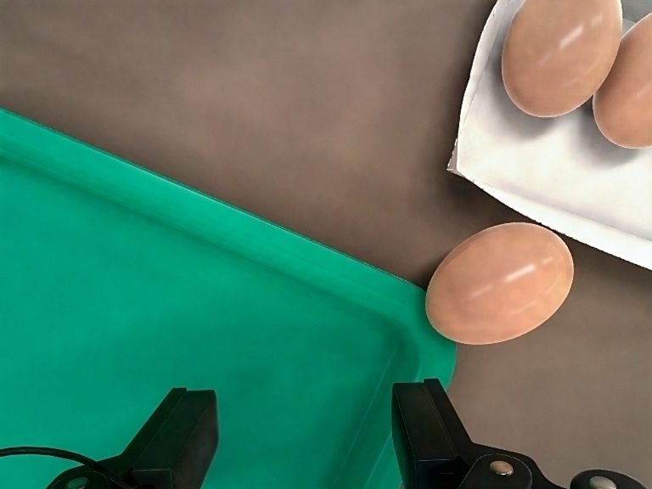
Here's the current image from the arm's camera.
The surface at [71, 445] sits 23.2cm from the camera.
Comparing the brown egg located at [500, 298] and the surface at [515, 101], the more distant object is the surface at [515, 101].
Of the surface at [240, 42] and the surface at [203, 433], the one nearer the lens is the surface at [203, 433].
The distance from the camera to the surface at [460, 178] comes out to 22.6cm.
